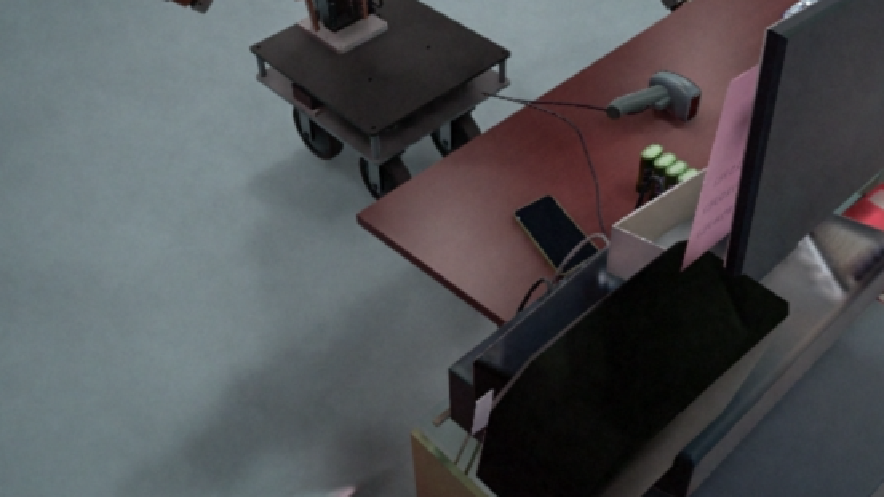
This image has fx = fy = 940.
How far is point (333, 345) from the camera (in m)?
2.259
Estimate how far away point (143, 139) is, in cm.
287.2
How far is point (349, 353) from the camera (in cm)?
223.9
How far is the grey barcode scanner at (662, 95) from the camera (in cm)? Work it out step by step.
Physical size ≈ 12.4 cm
Opposite edges: (626, 94), (701, 97)
Apparent size = √((701 - 626)² + (97 - 94)²) = 75 px
Distance = focal length · physical size / apparent size = 940 · 12.4 / 75 = 155.4 cm
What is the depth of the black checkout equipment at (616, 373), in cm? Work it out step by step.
Physical size ≈ 15.0 cm
Opposite edges: (569, 326), (687, 444)
Apparent size = √((687 - 569)² + (444 - 326)²) = 167 px
Distance = focal length · physical size / apparent size = 940 · 15.0 / 167 = 84.4 cm
